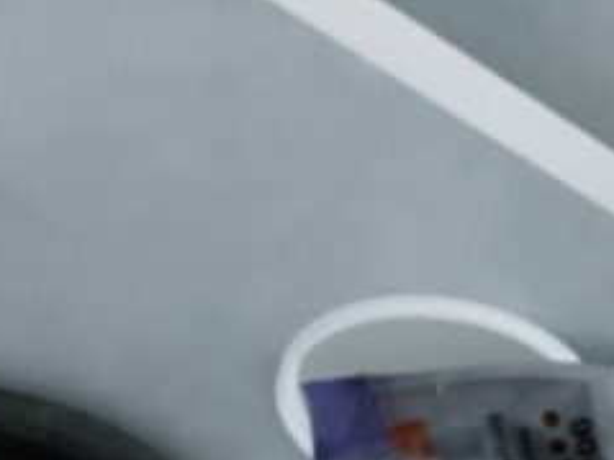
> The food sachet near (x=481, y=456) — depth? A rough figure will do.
That's 28 cm.
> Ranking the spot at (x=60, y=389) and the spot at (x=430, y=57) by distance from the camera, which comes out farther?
The spot at (x=60, y=389), by depth.
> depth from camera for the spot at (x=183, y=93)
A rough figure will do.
24 cm, roughly.
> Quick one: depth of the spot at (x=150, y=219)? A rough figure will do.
Around 27 cm.
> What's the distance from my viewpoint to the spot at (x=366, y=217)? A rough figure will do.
Around 25 cm.
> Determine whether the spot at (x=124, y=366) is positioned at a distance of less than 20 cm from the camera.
nope
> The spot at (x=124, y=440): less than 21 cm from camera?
nope
